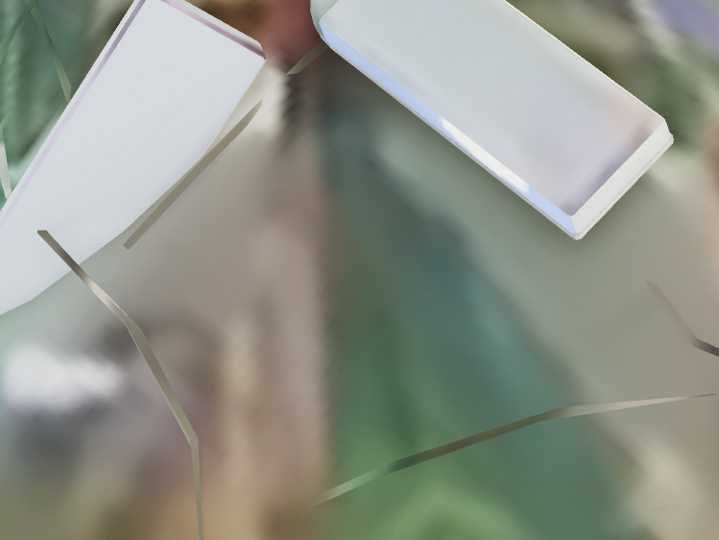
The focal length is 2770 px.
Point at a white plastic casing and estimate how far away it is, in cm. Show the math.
Pixel: (425, 50)
Edges: (438, 132), (528, 17)
Apparent size = sqrt((528 - 438)^2 + (132 - 17)^2) = 146 px
Actual size: about 2.1 cm
Distance from the camera = focal length * actual size / apparent size = 2770 * 2.1 / 146 = 39.8 cm
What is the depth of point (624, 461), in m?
0.369
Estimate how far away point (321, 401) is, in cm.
38.1
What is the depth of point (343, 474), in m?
0.376
